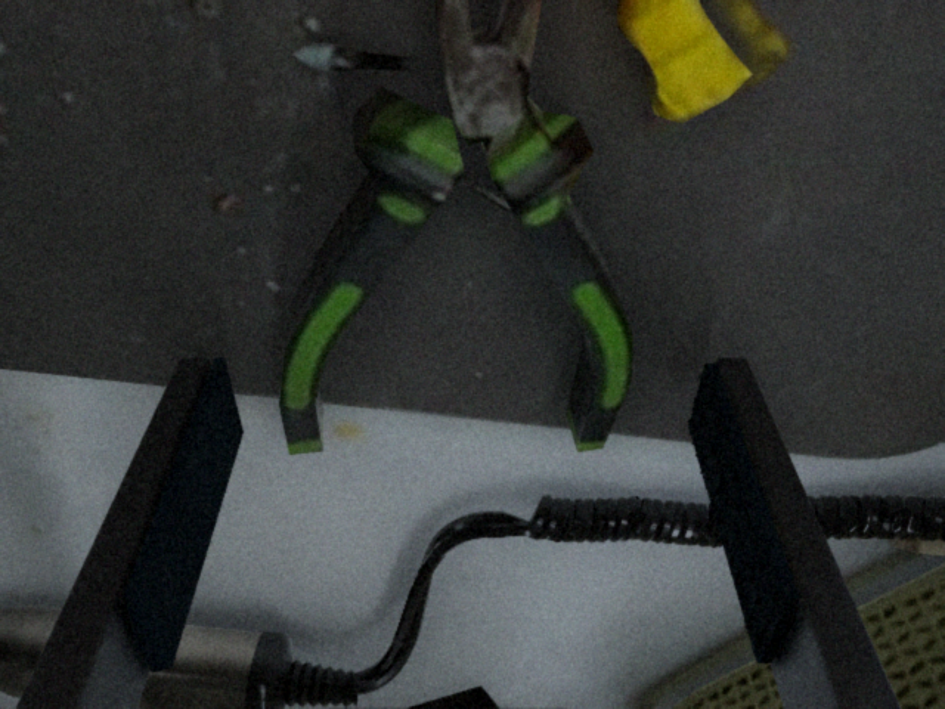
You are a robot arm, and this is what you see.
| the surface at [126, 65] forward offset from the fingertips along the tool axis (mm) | 15 |
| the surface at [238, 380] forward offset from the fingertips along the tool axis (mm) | 14 |
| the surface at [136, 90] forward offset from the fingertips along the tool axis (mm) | 15 |
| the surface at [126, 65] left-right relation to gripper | left |
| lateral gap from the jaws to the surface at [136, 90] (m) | 0.055 left |
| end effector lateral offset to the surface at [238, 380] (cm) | 4.9 left |
